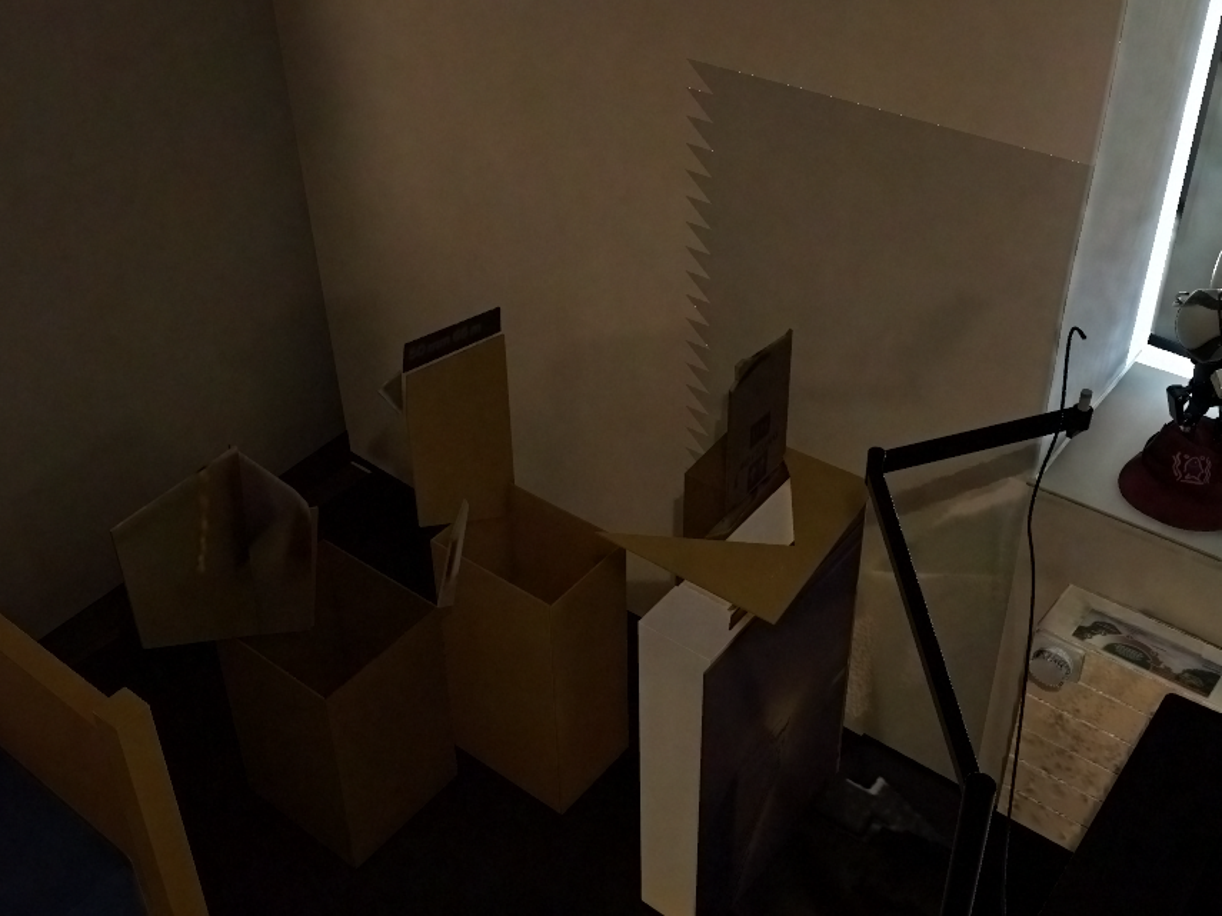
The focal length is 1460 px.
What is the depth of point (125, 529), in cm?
227.6
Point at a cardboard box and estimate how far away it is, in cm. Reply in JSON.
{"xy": [713, 490], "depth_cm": 236.0}
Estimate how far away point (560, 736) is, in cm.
263.8
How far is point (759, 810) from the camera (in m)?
2.486
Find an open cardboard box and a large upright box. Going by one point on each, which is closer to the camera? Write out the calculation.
Open cardboard box: pixel (563, 722), depth ≈ 262.7 cm
Large upright box: pixel (705, 709), depth ≈ 214.0 cm
Comparison: 214.0 < 262.7
Closer: large upright box
